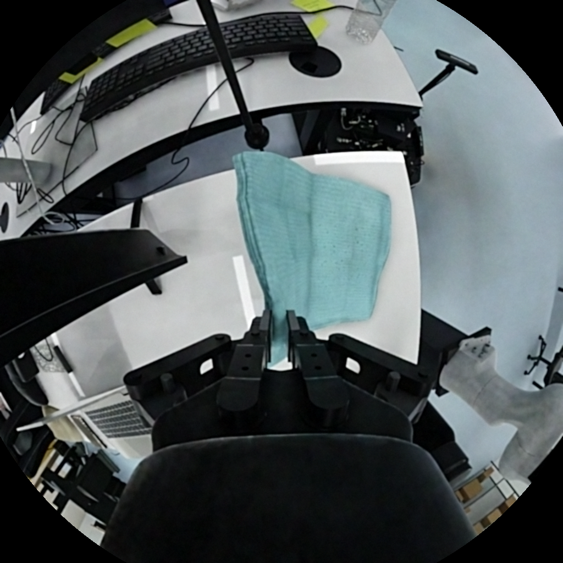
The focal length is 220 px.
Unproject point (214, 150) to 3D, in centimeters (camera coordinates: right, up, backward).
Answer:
(-34.4, 66.7, -96.0)

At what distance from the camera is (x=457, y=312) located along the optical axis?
1.211 meters

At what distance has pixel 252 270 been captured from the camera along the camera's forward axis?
1.027 feet

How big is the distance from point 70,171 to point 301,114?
1045 mm

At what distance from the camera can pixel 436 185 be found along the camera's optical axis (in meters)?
1.026

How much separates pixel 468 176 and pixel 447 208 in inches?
14.38

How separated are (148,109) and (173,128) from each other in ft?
0.255

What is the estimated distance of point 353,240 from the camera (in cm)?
28.8

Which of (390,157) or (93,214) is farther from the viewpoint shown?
(93,214)

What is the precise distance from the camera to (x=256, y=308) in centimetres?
32.5

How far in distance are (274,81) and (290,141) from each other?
0.824 metres

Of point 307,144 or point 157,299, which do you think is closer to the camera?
point 157,299

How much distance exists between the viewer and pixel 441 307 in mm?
1195

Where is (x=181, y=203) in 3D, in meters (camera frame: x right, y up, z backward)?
(-0.147, 0.115, -0.288)

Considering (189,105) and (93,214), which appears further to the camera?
(93,214)

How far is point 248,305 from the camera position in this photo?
0.324 meters

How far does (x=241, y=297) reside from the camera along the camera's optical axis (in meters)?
0.321
